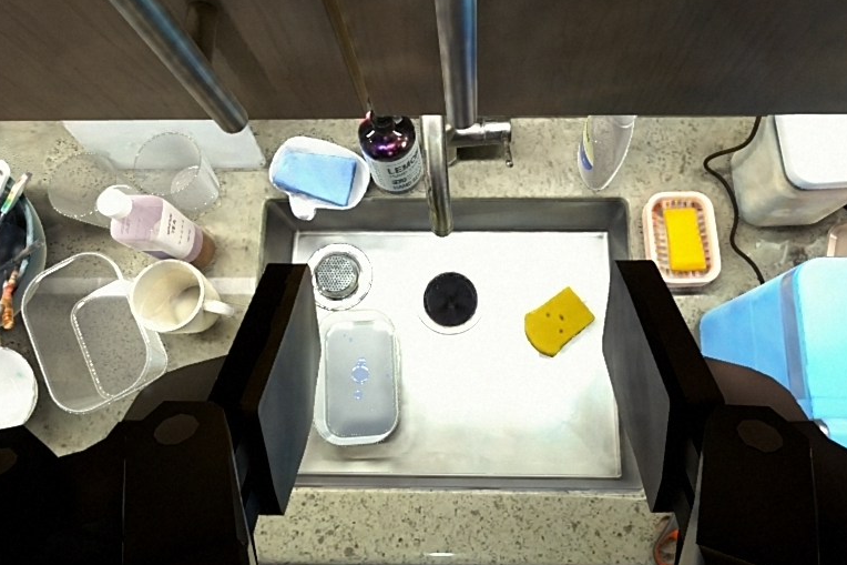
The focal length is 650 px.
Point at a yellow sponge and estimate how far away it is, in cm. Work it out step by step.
Position in the image: (547, 325)
Edge pixels: (530, 343), (581, 300)
Size in the image = √((581 − 530)² + (343 − 300)²) = 67 px
True size ≈ 10.6 cm
Distance from the camera = focal length × true size / size in the image = 650 × 10.6 / 67 = 102.8 cm
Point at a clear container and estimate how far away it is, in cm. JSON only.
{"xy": [103, 329], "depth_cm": 88.8}
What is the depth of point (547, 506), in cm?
80.8
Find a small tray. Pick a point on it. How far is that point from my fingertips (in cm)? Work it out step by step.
Where the fingertips would meet: pixel (461, 292), depth ≈ 12.6 cm
Small tray: pixel (657, 253), depth ≈ 86.5 cm
Forward = object depth − fingertip depth = 86.5 − 12.6 = 73.9 cm
Right of the fingertips ≈ 27.1 cm
Down from the fingertips ≈ 0.5 cm
Distance = √(forward² + right² + down²) = √(73.9² + 27.1² + 0.5²) = 78.7 cm
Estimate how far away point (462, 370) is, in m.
1.01
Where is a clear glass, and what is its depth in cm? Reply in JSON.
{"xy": [180, 173], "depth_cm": 93.7}
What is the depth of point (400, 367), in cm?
102.0
